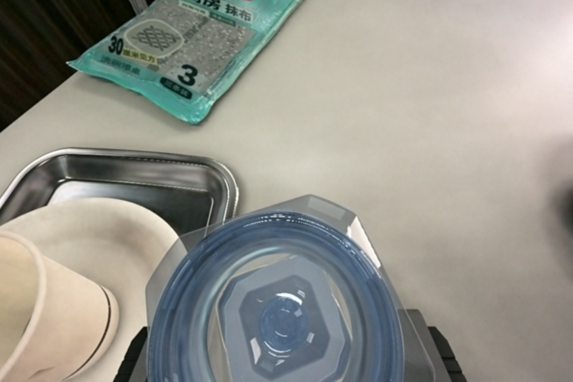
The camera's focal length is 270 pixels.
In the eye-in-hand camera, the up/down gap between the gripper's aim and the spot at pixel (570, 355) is three inches down.
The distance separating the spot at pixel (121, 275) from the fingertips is six inches.
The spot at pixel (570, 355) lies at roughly seven inches from the camera.
